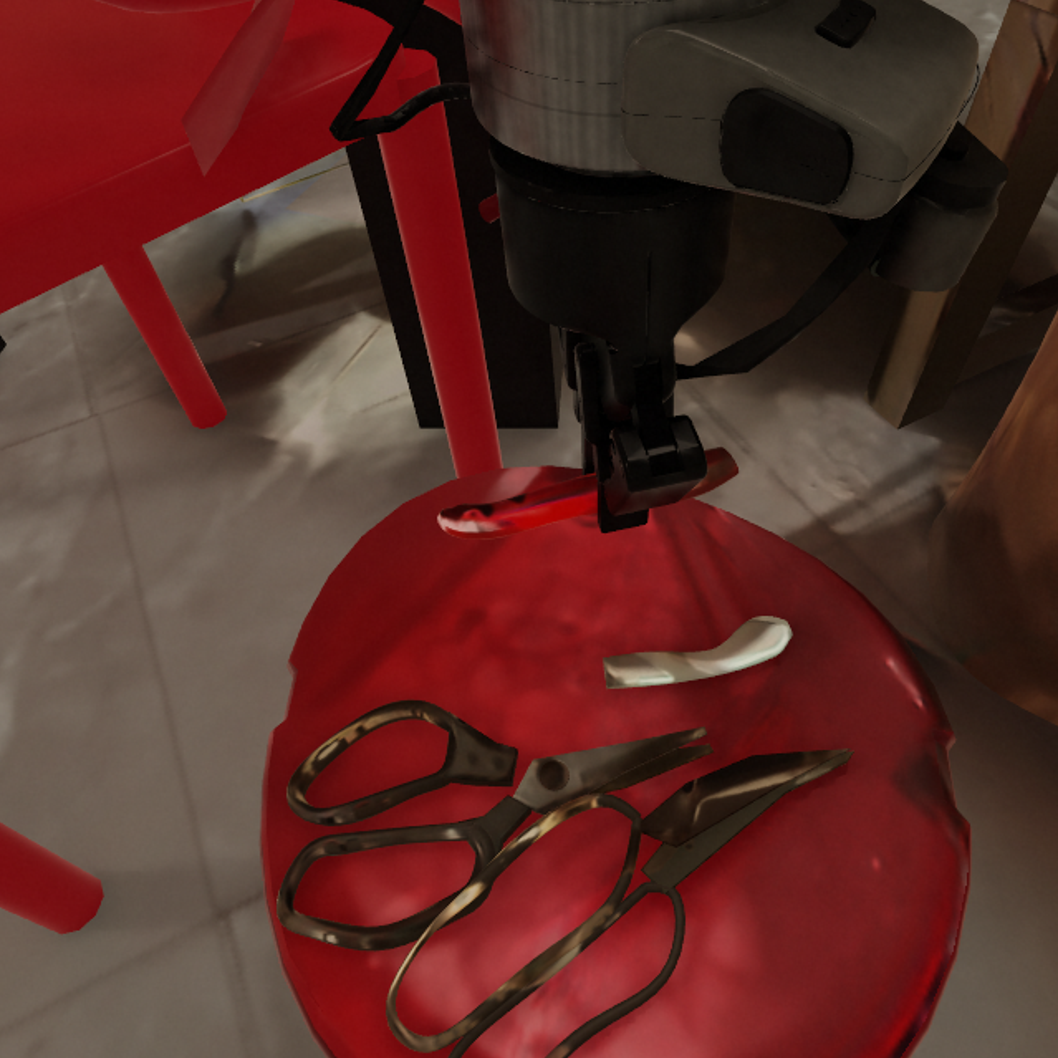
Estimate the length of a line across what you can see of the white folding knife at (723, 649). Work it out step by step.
Real size ≈ 9.8 cm
Opposite edges: (606, 681), (791, 632)
Size in pixels = √((791 − 606)² + (681 − 632)²) = 191 px
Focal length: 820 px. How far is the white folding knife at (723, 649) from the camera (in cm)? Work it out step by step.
Distance from the camera = focal length × real size / size in pixels = 820 × 9.8 / 191 = 42.1 cm
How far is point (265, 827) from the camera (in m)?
0.381
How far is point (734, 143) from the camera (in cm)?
19.0
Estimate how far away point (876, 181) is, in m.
0.182
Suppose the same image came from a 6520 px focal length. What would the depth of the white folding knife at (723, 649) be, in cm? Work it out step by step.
Distance from the camera = focal length × real size / size in pixels = 6520 × 9.8 / 191 = 334.5 cm
